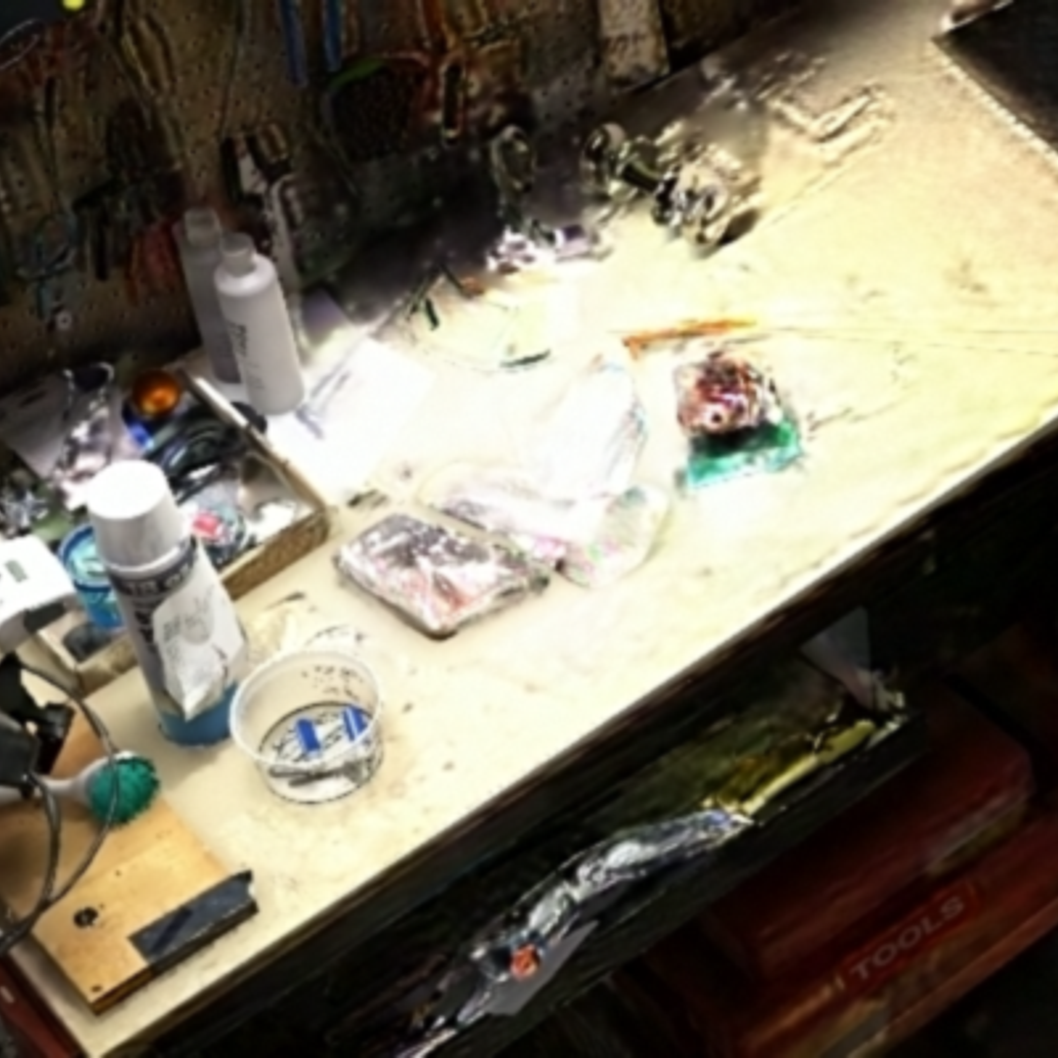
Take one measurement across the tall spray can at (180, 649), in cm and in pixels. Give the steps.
True span ≈ 8.3 cm
Edge pixels: (140, 664), (243, 628)
Span in the image = √((243 − 140)² + (664 − 628)²) = 109 px
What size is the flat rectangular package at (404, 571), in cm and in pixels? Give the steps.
True span ≈ 14.9 cm
Edge pixels: (338, 550), (507, 606)
Span in the image = √((507 − 338)² + (606 − 550)²) = 178 px
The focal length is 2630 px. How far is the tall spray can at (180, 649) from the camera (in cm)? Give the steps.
Distance from the camera = focal length × true span / span in the image = 2630 × 8.3 / 109 = 200.3 cm
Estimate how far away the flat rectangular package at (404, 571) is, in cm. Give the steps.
Distance from the camera = focal length × true span / span in the image = 2630 × 14.9 / 178 = 220.2 cm
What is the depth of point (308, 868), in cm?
193.7
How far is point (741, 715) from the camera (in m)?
2.16
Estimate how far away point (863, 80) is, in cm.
250.5
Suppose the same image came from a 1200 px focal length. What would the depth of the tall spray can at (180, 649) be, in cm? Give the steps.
Distance from the camera = focal length × true span / span in the image = 1200 × 8.3 / 109 = 91.4 cm
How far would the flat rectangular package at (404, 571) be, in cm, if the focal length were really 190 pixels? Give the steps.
Distance from the camera = focal length × true span / span in the image = 190 × 14.9 / 178 = 15.9 cm
